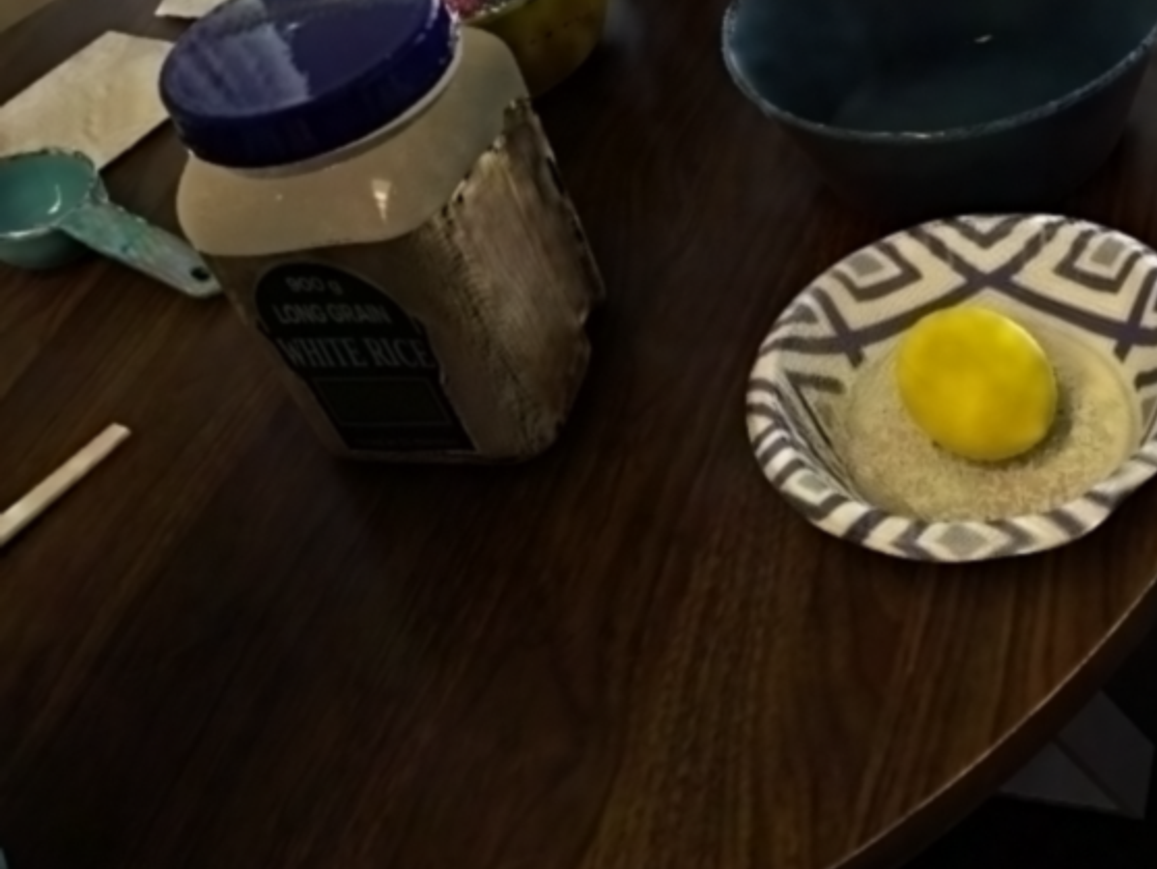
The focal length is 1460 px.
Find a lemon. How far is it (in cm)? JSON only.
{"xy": [998, 370], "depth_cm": 45.2}
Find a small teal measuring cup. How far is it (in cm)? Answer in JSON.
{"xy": [61, 181], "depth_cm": 69.5}
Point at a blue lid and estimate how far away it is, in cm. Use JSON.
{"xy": [229, 88], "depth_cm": 44.1}
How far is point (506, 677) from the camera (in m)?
0.47
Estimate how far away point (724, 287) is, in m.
0.57
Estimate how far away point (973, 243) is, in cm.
51.3
